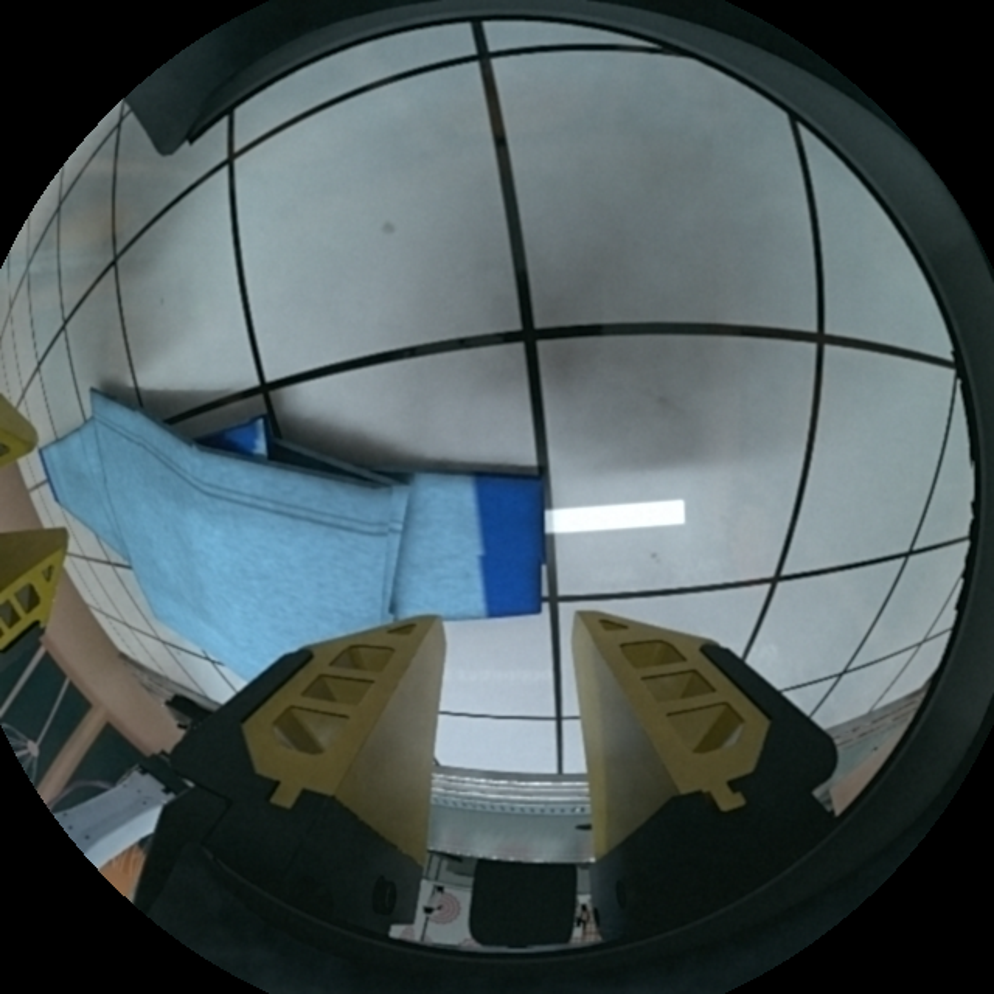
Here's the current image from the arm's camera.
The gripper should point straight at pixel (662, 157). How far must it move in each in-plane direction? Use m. right: 0.043, up: 0.129
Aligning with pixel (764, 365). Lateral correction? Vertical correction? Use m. right: 0.081, up: 0.068
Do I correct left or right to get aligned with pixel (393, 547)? left
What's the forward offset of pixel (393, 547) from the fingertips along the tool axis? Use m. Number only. 0.042
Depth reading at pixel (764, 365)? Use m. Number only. 0.094
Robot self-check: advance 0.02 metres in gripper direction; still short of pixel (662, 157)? yes
